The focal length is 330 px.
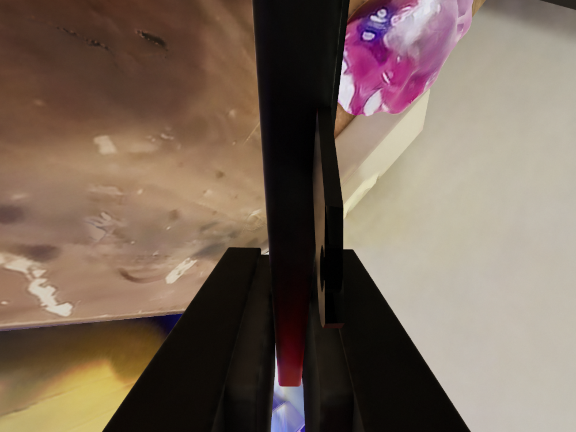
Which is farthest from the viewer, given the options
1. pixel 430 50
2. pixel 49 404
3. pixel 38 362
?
pixel 38 362

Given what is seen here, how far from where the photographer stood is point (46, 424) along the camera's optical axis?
224 mm

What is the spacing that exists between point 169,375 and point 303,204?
0.067 ft

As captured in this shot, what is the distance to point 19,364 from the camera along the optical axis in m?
0.246

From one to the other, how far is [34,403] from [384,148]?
13.04 inches

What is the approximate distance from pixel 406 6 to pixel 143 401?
0.814 feet

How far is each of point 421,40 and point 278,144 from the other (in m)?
0.232

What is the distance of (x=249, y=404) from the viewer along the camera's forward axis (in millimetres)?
30

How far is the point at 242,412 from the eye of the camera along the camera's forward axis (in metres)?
0.030

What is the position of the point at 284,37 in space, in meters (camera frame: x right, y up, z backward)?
(0.000, 0.012, -0.021)

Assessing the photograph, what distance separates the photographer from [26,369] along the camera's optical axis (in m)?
0.246

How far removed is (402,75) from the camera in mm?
220

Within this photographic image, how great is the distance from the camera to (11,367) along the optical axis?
0.240m

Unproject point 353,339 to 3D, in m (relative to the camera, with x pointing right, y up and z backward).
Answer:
(0.007, -0.014, -0.036)

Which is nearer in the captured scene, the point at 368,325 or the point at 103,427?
the point at 368,325

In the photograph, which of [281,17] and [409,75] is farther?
[409,75]

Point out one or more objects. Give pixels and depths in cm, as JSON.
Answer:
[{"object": "black laptop battery", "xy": [297, 186], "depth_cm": 3.0}]

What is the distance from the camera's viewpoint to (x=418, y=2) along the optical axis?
0.203 m
